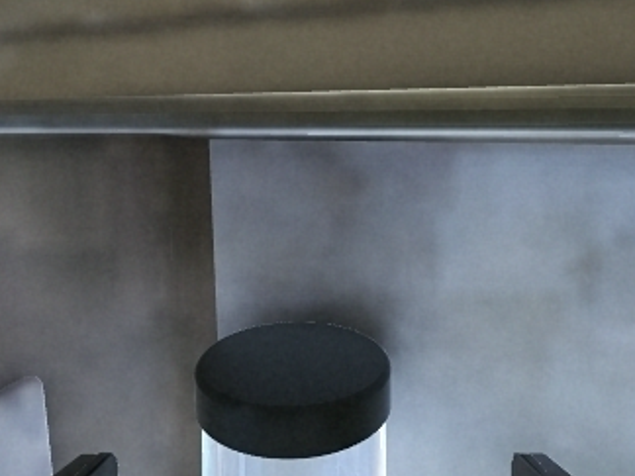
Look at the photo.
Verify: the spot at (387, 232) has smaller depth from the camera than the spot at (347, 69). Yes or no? no
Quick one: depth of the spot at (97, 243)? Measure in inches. It's about 5.9 inches away.
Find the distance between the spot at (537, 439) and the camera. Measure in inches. 5.9 inches or so.
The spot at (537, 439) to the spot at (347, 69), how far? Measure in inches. approx 4.8 inches
